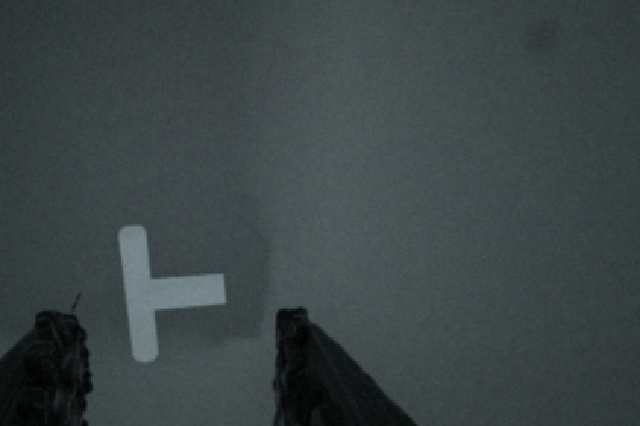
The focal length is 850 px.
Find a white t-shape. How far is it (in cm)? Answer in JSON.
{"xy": [141, 305], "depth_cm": 10.2}
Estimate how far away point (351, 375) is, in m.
0.078
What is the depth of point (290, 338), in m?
0.087
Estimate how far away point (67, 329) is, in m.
0.087
